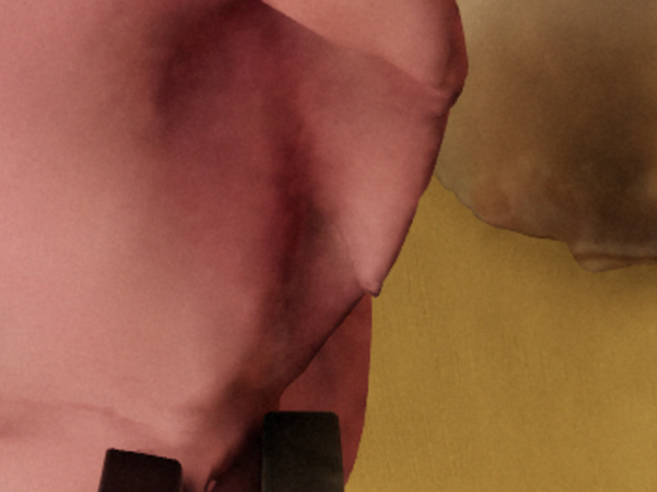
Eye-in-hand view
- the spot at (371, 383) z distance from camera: 16.8 inches
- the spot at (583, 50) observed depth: 12.6 inches
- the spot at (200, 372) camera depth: 4.7 inches
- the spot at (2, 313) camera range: 4.4 inches
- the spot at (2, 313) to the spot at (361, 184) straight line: 1.3 inches
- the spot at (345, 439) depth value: 10.1 inches
